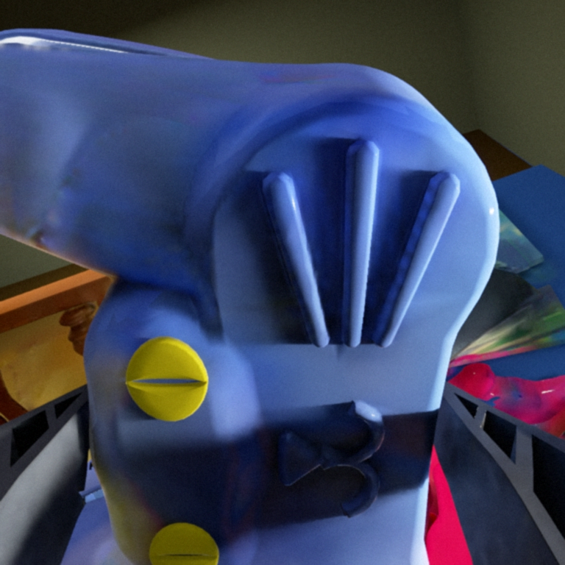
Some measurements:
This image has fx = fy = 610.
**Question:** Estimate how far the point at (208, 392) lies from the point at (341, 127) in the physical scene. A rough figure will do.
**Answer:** Best guess: 4 cm.

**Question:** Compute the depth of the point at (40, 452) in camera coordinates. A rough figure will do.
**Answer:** It's roughly 8 cm from the lens.

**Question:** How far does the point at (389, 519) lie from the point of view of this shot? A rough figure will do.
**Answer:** It's 11 cm away.

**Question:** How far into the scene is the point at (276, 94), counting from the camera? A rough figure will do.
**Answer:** Around 8 cm.

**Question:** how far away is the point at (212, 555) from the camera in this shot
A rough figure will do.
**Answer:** The camera is 10 cm from the point at (212, 555).

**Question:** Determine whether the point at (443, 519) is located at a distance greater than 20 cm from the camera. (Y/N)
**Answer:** Y

